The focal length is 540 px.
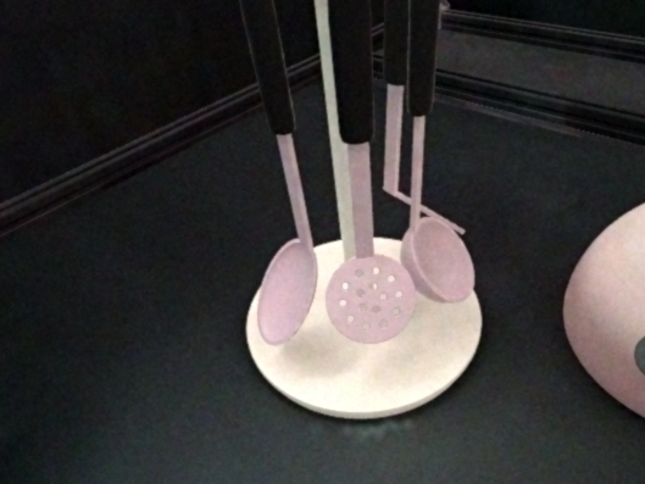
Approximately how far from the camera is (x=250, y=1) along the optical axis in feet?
0.569

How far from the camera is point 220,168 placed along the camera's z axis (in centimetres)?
45.4

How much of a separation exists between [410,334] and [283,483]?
0.314 feet

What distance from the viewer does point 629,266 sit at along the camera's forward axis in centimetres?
23.5

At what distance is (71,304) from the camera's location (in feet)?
1.123

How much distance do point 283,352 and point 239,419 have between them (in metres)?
0.039

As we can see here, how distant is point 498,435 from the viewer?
0.800ft

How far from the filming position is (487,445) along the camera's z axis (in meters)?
0.241

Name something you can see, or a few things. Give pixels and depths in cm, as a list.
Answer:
- toy ladle (435, 271): 26.8 cm
- toy serving spoon (301, 265): 25.4 cm
- toy skimmer (343, 4): 16.1 cm

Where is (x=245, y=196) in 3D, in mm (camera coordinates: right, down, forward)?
(-59, -35, 417)

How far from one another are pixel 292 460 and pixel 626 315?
0.526 feet

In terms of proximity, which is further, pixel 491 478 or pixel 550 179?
pixel 550 179

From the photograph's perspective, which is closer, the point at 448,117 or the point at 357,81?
the point at 357,81

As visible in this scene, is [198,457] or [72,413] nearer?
[198,457]

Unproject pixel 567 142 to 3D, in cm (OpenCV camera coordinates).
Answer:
(20.0, -8.1, 43.3)

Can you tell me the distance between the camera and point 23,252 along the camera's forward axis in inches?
15.33

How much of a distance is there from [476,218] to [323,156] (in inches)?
5.75

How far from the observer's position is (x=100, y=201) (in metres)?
0.432
